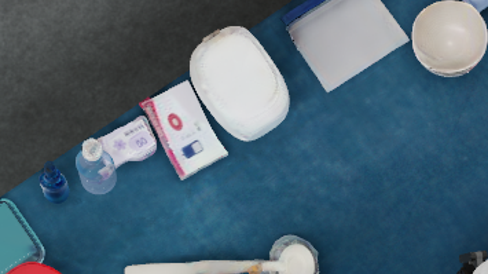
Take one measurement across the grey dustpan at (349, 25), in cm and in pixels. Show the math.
Actual size ≈ 15.3 cm
Endpoints: (302, 56), (383, 4)
Size in pixels = √((383 - 302)² + (56 - 4)²) = 96 px
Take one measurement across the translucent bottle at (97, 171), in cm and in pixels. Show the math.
Actual size ≈ 5.7 cm
Endpoints: (78, 173), (115, 171)
Size in pixels = √((115 - 78)² + (173 - 171)²) = 37 px
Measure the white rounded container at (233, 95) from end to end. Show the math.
Actual size ≈ 17.2 cm
Endpoints: (207, 35), (270, 130)
Size in pixels = √((270 - 207)² + (130 - 35)²) = 114 px
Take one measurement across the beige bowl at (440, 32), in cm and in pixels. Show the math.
Actual size ≈ 11.3 cm
Endpoints: (450, 0), (450, 72)
Size in pixels = 72 - 0 = 72 px
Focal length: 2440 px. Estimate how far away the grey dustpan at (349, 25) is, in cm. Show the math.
Depth = focal length × actual size / size in pixels = 2440 × 15.3 / 96 = 388.9 cm
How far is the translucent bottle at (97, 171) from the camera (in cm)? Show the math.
Depth = focal length × actual size / size in pixels = 2440 × 5.7 / 37 = 375.9 cm
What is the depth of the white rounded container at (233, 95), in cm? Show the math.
Depth = focal length × actual size / size in pixels = 2440 × 17.2 / 114 = 368.1 cm
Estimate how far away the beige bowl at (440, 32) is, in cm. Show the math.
Depth = focal length × actual size / size in pixels = 2440 × 11.3 / 72 = 382.9 cm
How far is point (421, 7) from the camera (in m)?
3.84
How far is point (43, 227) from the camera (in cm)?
371.7
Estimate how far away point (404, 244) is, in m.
3.74
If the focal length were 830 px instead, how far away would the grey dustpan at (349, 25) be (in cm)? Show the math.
Depth = focal length × actual size / size in pixels = 830 × 15.3 / 96 = 132.3 cm
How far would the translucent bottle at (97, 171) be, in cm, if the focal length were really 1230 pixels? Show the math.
Depth = focal length × actual size / size in pixels = 1230 × 5.7 / 37 = 189.5 cm
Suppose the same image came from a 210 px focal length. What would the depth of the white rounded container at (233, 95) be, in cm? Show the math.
Depth = focal length × actual size / size in pixels = 210 × 17.2 / 114 = 31.7 cm
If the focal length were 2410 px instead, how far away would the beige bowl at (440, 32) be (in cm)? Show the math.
Depth = focal length × actual size / size in pixels = 2410 × 11.3 / 72 = 378.2 cm
